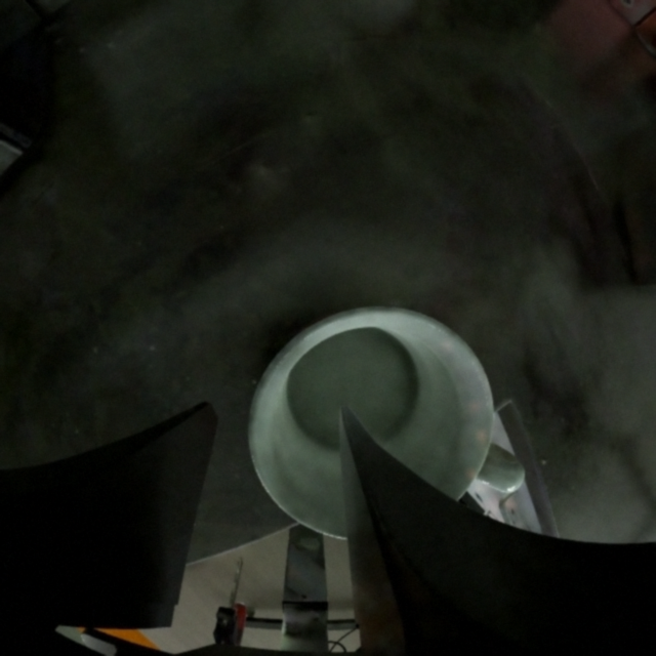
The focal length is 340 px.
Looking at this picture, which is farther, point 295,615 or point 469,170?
point 295,615

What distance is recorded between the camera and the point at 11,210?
0.627 ft

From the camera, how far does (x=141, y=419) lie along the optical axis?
202 mm

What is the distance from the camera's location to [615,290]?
0.212 m

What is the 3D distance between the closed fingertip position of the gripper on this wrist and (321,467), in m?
0.065

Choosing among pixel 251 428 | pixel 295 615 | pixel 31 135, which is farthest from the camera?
pixel 295 615

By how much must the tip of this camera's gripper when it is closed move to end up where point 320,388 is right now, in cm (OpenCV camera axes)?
(1.4, 0.7, 8.3)

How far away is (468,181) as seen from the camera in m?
0.205

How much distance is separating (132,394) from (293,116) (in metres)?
0.221

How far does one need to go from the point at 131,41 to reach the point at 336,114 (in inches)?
8.68

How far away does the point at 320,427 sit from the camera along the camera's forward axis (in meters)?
0.198

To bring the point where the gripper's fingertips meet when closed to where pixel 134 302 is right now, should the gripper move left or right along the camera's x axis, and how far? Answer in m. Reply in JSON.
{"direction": "left", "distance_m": 0.111}

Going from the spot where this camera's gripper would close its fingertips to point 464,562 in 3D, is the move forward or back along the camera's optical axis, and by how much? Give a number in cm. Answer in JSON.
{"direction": "back", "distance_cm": 9.0}

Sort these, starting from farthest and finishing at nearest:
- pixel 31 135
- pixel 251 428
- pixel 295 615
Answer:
pixel 295 615, pixel 31 135, pixel 251 428

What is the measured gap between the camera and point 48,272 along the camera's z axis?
7.69 inches

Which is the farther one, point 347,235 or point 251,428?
point 347,235

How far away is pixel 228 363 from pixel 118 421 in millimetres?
98

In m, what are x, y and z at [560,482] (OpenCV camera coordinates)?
(0.197, 0.131, 0.215)

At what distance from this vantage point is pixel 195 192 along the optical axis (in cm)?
19.8

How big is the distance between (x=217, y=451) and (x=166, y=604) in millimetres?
143

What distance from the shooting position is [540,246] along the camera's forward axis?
208 millimetres

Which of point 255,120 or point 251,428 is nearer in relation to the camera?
point 251,428

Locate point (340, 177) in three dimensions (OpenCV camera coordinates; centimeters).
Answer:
(0.8, -9.7, 20.2)

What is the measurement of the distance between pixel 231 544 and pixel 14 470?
0.712ft

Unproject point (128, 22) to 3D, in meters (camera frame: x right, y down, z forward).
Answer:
(-0.197, -0.302, 0.188)

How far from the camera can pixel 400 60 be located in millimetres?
200

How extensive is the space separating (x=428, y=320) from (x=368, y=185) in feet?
0.418
